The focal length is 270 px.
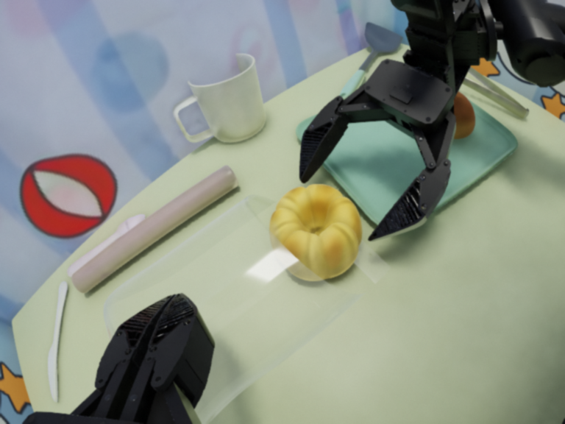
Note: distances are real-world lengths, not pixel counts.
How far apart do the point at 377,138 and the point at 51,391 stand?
55.8cm

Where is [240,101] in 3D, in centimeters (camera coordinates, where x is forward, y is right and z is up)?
(33.8, -5.6, 14.7)

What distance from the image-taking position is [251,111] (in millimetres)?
361

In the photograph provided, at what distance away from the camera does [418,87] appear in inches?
7.97

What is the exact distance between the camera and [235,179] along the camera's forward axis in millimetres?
323

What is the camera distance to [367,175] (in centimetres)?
31.7

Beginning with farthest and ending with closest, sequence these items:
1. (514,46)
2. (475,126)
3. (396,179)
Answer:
1. (475,126)
2. (396,179)
3. (514,46)

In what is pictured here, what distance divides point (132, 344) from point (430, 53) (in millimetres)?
317

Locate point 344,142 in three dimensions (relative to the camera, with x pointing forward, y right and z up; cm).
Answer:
(35.6, 8.4, 9.4)

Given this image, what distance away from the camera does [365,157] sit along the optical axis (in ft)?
1.099

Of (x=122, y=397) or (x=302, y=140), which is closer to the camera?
(x=122, y=397)

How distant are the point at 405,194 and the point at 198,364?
19.6cm

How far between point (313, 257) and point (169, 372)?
148 millimetres

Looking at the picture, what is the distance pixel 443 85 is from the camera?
0.622 feet

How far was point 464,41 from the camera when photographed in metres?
0.196

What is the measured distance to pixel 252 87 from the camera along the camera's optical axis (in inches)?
13.41

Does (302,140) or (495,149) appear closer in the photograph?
(302,140)
